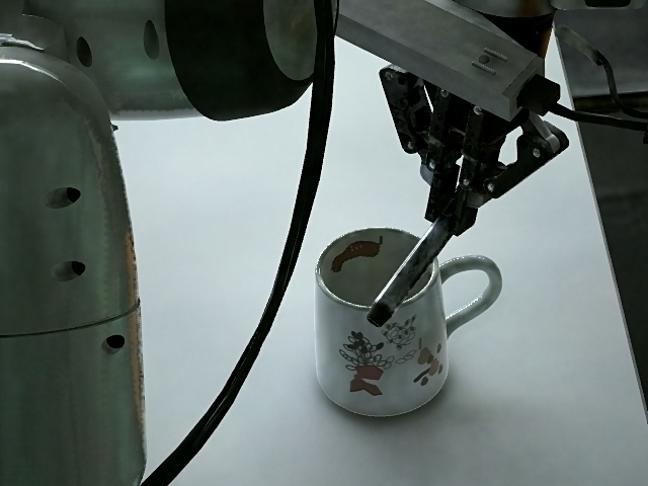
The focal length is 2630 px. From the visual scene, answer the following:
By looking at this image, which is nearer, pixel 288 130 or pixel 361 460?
pixel 361 460

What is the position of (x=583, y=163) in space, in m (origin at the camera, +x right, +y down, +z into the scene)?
(0.205, -0.063, 2.072)

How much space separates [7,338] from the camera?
1.05 meters

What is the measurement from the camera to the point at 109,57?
109.4cm

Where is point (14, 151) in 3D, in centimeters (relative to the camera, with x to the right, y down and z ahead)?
(-12.3, -3.6, 104.1)

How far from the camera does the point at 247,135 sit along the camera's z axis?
2.12 metres

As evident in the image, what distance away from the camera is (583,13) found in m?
2.72

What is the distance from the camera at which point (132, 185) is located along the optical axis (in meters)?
2.08

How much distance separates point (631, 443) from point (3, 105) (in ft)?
2.94

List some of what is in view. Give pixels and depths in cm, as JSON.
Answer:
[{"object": "pen", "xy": [428, 252], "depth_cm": 169.9}]

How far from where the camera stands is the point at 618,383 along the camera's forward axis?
1.89 m

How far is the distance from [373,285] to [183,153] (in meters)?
0.27

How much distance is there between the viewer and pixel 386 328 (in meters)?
1.82

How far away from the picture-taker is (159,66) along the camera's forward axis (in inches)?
42.89

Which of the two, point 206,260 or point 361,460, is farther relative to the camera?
point 206,260

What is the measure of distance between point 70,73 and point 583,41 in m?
0.58

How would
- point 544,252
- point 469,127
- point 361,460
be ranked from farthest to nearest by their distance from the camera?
point 544,252, point 361,460, point 469,127

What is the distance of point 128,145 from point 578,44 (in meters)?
0.62
